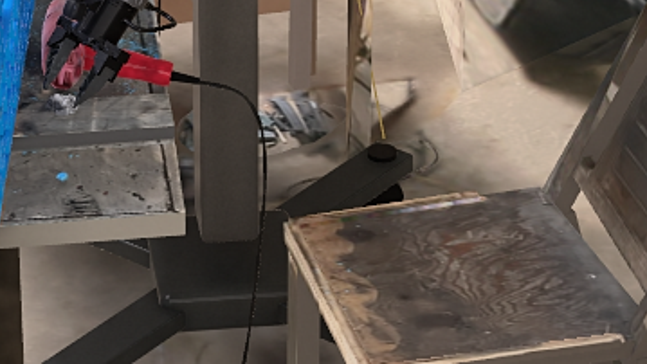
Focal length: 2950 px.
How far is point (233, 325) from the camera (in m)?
5.038
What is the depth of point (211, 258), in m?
5.110
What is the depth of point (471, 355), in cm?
424.2
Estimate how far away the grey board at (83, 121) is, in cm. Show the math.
True span ~ 22.5 cm
Edges: (14, 126), (172, 115)
Span in pixels = sqrt((172 - 14)**2 + (126 - 115)**2) = 158 px
Distance = focal length * true span / span in pixels = 2950 * 22.5 / 158 = 420.1 cm
